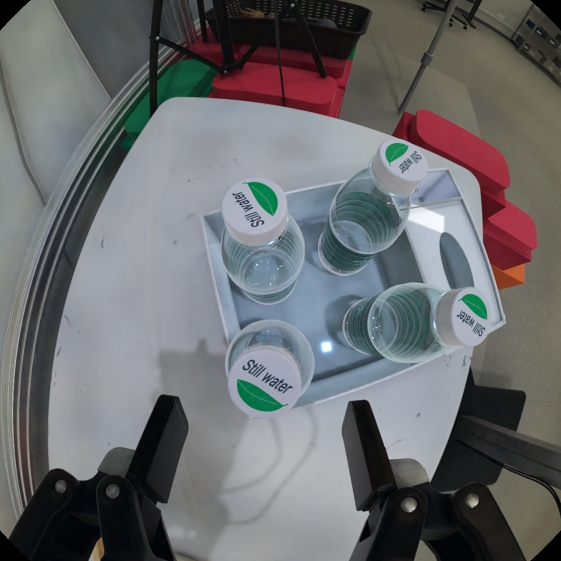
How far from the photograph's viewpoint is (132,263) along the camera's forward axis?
31.0 cm

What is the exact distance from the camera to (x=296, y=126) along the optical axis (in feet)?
1.16

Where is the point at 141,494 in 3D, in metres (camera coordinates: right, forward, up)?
(-0.040, 0.049, -0.061)

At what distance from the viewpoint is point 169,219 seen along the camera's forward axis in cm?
32.2

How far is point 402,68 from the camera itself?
112.2cm

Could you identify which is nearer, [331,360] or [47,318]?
[331,360]

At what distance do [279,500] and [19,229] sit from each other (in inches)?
25.15

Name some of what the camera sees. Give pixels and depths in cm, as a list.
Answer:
- tripod stand (225, 46): 36.8 cm
- water bottle (410, 317): 14.4 cm

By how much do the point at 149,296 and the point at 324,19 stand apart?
80.4 centimetres

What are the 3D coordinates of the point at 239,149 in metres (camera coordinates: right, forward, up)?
(-0.059, 0.343, 0.192)

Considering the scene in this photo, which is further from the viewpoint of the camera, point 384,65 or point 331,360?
point 384,65

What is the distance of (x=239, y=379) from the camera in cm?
10.3

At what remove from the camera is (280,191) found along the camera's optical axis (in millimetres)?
119

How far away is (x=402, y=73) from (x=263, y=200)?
69.09 inches

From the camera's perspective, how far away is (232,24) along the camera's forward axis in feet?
1.33

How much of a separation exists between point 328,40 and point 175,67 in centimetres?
38.3

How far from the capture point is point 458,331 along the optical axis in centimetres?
10.6

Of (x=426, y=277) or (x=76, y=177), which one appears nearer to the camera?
(x=426, y=277)
